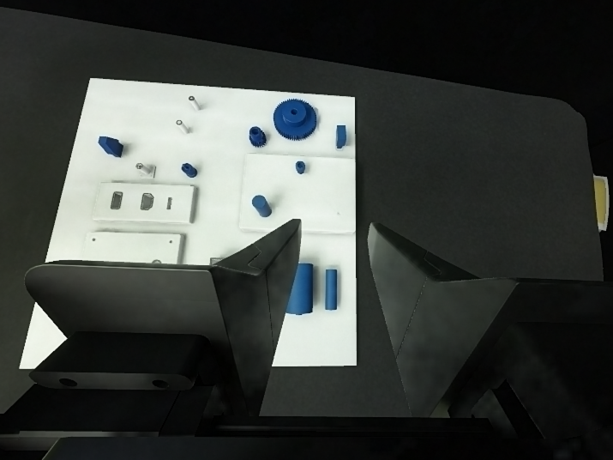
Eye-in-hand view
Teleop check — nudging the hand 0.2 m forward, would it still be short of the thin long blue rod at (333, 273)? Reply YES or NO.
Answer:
NO.
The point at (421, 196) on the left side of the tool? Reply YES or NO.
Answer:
NO.
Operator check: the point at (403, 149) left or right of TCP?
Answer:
right
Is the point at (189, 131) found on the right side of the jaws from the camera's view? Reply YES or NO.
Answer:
NO.
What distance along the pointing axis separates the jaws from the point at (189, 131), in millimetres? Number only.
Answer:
260
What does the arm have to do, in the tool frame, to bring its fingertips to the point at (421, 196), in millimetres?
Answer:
right 137, down 67, forward 221
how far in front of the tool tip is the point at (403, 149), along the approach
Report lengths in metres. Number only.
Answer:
0.271
